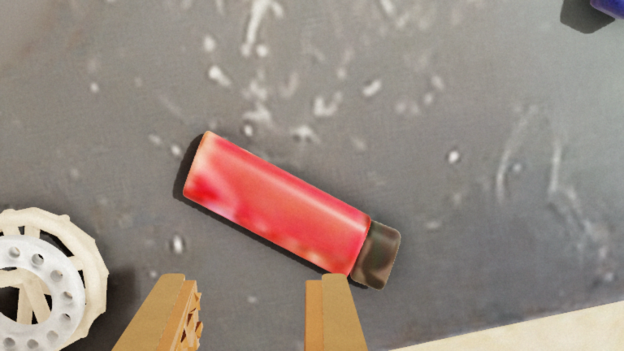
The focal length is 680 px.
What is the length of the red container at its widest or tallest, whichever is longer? About 77 mm.
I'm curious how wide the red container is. About 24 mm.
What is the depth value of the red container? About 232 mm.
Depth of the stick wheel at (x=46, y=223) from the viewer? About 237 mm.
